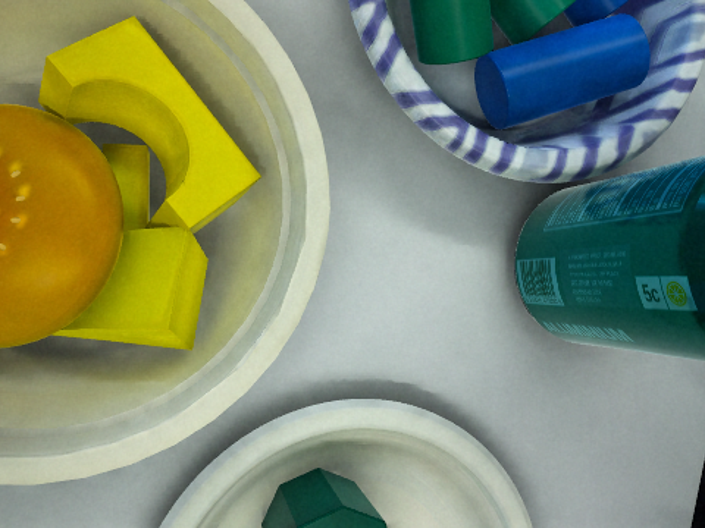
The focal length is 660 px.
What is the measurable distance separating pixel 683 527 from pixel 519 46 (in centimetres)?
22.3

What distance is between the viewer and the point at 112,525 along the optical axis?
0.23 meters

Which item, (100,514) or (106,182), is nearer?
(106,182)

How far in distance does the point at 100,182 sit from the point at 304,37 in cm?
10.5

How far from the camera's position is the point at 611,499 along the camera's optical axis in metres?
0.28

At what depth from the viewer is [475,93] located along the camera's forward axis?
0.894 ft

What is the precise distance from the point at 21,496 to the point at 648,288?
0.21 metres

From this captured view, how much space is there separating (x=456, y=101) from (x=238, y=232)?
106 mm

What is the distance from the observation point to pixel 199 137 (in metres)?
0.20

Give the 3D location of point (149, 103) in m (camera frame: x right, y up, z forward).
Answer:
(-0.061, 0.049, 0.203)

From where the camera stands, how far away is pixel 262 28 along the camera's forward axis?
194 mm

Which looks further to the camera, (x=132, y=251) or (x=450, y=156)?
(x=450, y=156)

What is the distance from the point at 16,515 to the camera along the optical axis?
0.23m

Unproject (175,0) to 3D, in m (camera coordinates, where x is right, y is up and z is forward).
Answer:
(-0.052, 0.077, 0.197)

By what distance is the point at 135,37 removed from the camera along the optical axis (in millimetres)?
200

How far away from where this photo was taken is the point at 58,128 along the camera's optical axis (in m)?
0.20

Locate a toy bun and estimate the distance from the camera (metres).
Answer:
[8,194], 0.188 metres

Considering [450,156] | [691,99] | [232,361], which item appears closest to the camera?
[232,361]

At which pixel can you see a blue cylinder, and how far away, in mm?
[607, 68], 245 mm

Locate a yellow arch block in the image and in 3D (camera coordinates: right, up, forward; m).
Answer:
(181, 125), at (-0.051, 0.041, 0.200)
